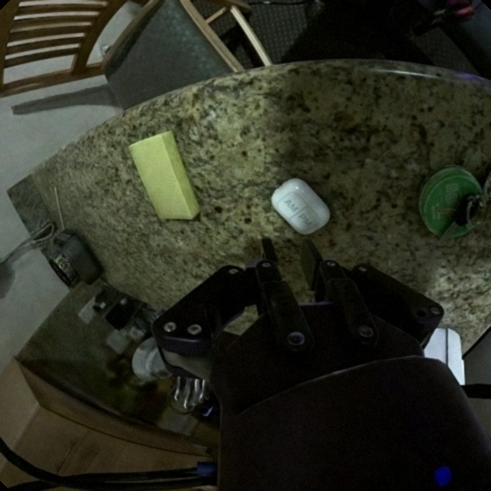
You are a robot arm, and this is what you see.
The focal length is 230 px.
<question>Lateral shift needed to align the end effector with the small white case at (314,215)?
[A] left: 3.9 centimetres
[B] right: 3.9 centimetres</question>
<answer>[B] right: 3.9 centimetres</answer>
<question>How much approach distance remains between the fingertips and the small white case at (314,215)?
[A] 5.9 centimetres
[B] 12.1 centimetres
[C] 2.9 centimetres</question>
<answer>[A] 5.9 centimetres</answer>
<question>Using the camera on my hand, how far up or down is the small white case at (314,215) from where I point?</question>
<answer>Up: 1.0 centimetres</answer>
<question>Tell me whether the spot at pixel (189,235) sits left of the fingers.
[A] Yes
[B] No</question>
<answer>[A] Yes</answer>
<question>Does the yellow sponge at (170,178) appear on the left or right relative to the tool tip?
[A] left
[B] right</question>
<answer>[A] left</answer>
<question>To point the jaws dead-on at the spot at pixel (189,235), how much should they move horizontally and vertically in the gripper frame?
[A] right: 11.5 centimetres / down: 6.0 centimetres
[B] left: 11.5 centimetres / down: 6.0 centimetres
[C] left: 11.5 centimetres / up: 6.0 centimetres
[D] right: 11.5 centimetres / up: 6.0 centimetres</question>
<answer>[B] left: 11.5 centimetres / down: 6.0 centimetres</answer>
